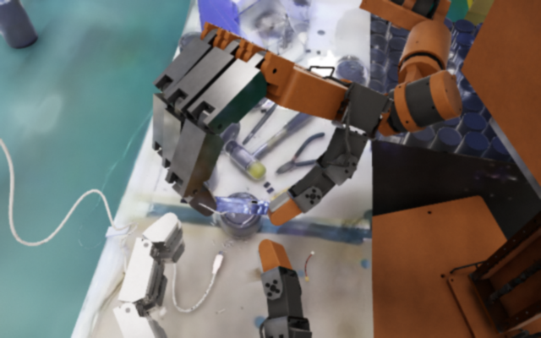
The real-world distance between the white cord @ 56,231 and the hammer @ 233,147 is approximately 0.31 m.
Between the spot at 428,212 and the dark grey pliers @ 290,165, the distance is 0.62 m.
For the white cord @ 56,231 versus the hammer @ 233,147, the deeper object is the hammer.
